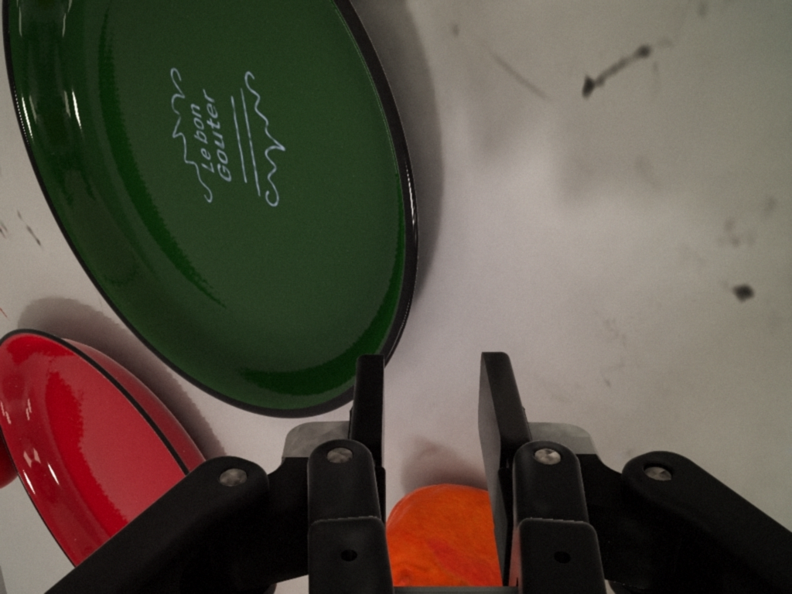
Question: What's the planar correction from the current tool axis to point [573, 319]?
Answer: It's 5.0 centimetres to the right and 1.7 centimetres down in the gripper's frame.

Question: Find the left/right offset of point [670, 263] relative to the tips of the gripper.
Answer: I'd say 7.2 centimetres to the right.

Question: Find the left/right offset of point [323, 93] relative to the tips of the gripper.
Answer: I'd say 3.4 centimetres to the left.

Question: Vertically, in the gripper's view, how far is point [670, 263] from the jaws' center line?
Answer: Shift 1.1 centimetres up to line up.

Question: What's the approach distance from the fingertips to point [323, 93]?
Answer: Estimated 12.3 centimetres.

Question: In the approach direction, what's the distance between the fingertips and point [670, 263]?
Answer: Around 5.1 centimetres to go.

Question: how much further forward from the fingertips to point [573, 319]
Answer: Around 7.0 centimetres forward.

